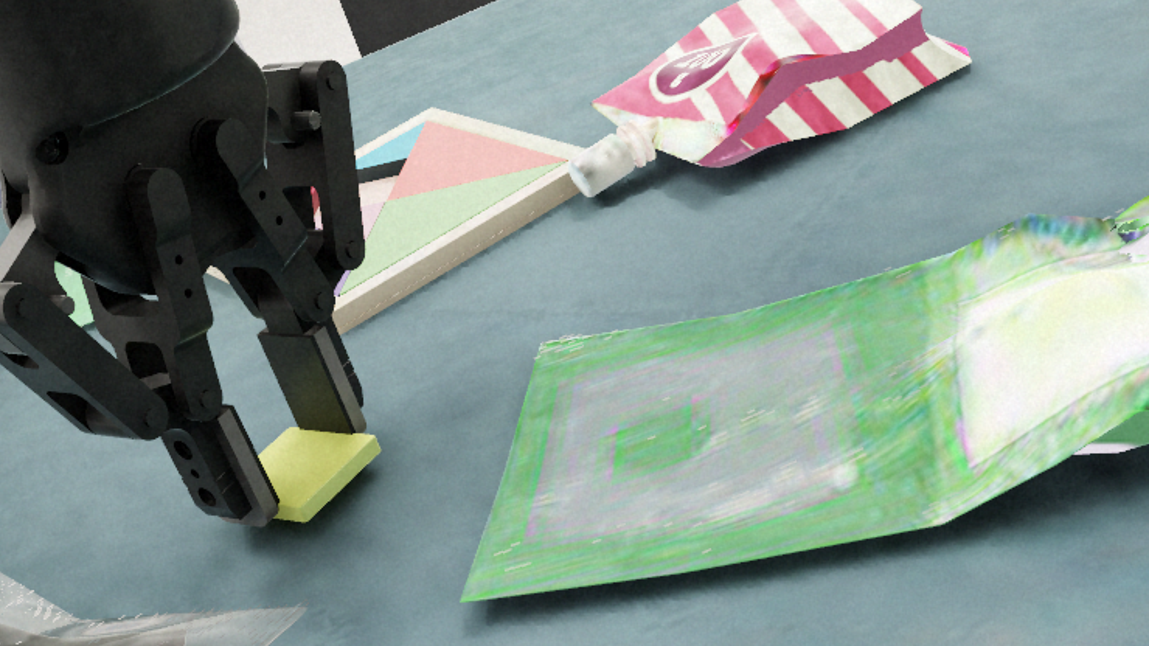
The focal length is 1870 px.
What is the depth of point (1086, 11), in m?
0.67
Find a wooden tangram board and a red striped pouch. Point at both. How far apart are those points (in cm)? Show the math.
Wooden tangram board: at (392, 288), depth ≈ 63.4 cm
Red striped pouch: at (786, 87), depth ≈ 63.6 cm
Difference across the image ≈ 15.0 cm
Depth difference = 63.6 − 63.4 = 0.2 cm
Total distance = √(difference across the image² + depth difference²) = √(15.0² + 0.2²) = 15.0 cm
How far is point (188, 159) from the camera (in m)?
0.49
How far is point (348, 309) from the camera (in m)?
0.63
